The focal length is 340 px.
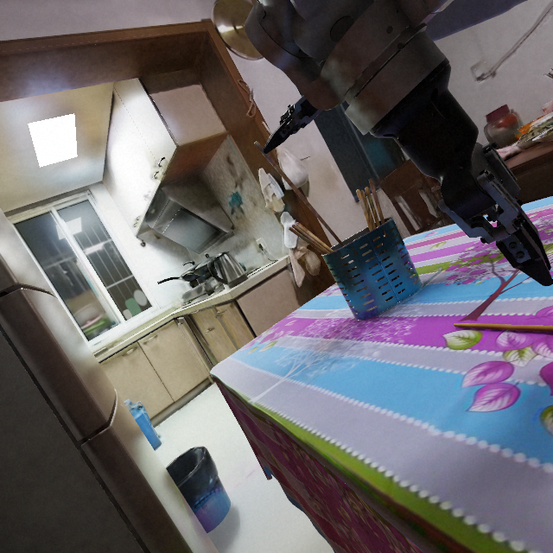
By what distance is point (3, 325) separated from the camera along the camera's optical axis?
67.9cm

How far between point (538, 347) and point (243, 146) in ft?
6.46

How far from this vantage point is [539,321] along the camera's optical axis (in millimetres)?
363

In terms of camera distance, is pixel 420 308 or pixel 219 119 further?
pixel 219 119

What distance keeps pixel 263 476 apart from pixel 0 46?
211.0cm

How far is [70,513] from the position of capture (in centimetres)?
68.2

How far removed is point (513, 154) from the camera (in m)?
1.49

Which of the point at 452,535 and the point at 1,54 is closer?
the point at 452,535

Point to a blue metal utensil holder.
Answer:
(370, 290)

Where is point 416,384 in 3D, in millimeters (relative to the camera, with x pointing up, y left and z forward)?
(-118, -153, 369)

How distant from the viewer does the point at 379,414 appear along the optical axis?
354 mm

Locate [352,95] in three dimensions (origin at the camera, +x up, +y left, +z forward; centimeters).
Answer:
(13.8, -5.7, 25.8)

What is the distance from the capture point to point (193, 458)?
1.58 m

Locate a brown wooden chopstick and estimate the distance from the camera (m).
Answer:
(530,328), 0.351 m

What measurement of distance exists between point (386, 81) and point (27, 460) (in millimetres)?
867

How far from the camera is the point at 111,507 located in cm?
71.1

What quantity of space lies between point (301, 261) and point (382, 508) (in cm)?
191.1

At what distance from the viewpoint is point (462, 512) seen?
0.22 meters

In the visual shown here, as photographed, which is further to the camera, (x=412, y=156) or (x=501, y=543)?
(x=412, y=156)
